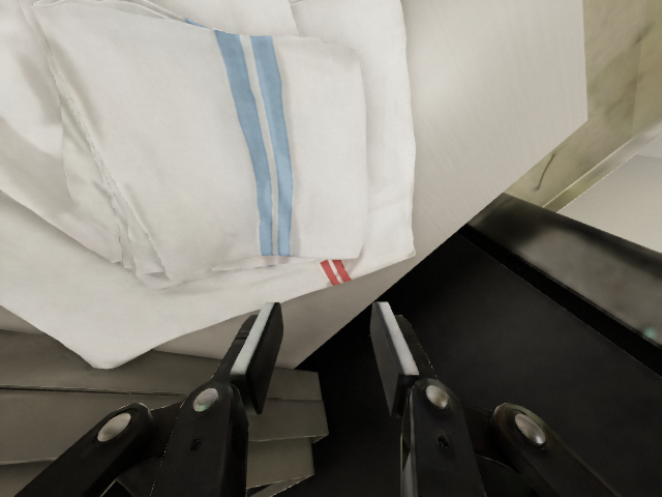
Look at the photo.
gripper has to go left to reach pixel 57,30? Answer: yes
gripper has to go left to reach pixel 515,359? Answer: no
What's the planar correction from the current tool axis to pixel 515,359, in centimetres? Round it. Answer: right 19, down 11
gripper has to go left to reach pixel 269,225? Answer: yes
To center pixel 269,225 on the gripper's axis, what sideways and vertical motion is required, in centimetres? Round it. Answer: left 4, up 3
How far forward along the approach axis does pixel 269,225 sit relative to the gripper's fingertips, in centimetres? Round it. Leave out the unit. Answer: 6
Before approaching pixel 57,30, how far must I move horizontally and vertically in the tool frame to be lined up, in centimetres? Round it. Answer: left 10, up 11
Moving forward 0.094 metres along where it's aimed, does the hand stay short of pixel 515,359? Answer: no
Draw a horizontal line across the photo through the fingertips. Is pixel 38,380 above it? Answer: no
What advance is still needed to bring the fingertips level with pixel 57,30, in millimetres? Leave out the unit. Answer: 20
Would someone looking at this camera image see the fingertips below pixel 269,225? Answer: yes
